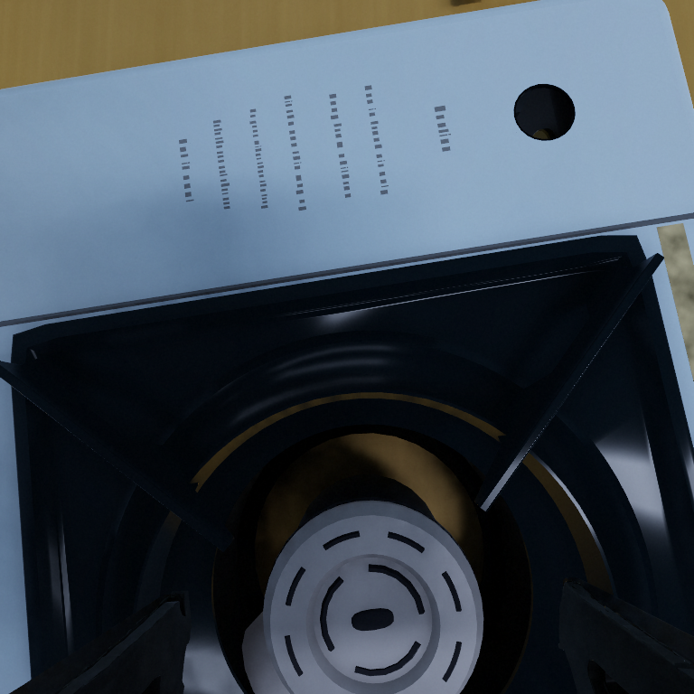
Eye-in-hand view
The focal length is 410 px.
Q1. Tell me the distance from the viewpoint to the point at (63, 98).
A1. About 14.9 cm

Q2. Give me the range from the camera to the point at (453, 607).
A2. About 12.2 cm

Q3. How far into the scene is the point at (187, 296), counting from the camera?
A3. About 14.0 cm

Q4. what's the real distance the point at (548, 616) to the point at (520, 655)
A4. About 1.7 cm

